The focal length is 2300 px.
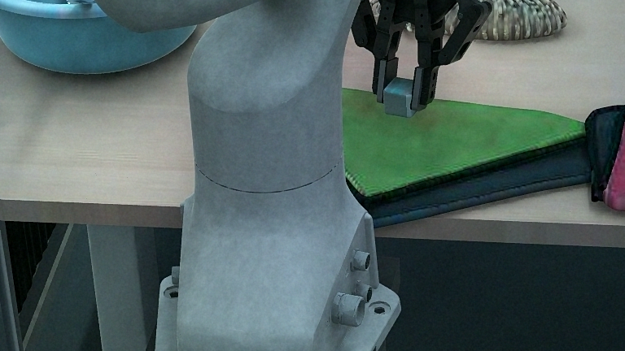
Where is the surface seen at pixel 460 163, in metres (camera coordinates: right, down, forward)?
(0.123, -0.010, 1.915)

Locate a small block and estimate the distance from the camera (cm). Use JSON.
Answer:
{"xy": [391, 101], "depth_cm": 192.2}

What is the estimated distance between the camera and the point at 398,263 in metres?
1.79

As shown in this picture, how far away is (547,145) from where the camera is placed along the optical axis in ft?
6.35

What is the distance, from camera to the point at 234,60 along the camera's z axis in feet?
5.29

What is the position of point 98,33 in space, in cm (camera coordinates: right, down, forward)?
(-19.0, -12.6, 203.9)

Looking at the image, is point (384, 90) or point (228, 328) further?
point (384, 90)

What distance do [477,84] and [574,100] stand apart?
0.294ft

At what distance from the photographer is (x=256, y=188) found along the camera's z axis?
5.389 ft

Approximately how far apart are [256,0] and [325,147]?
0.450 ft

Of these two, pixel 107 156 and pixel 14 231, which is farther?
pixel 14 231

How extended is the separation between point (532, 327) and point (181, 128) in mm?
984

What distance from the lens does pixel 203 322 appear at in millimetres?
1644

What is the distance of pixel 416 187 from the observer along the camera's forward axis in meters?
1.89

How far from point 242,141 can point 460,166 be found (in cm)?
33.7

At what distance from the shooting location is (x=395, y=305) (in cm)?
174.1

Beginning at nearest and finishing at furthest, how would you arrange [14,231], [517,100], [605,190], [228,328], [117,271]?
[228,328] < [605,190] < [517,100] < [117,271] < [14,231]

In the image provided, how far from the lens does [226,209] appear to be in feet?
5.45
